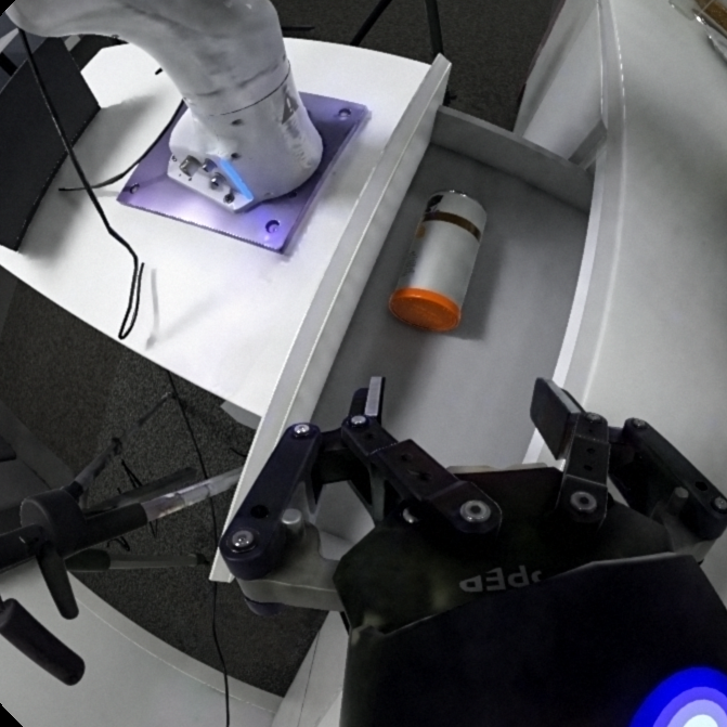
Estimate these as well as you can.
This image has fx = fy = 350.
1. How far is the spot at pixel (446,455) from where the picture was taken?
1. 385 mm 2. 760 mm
1. 385 mm
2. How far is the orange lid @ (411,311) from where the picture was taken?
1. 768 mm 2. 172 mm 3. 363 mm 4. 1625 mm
3. 363 mm
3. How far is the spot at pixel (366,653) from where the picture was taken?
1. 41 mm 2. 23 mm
1. 41 mm
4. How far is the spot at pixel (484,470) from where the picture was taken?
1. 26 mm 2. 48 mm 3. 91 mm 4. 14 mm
3. 91 mm
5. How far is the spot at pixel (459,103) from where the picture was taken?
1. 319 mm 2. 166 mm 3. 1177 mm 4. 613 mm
3. 1177 mm
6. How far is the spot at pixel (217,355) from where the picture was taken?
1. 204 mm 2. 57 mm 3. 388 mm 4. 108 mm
3. 388 mm
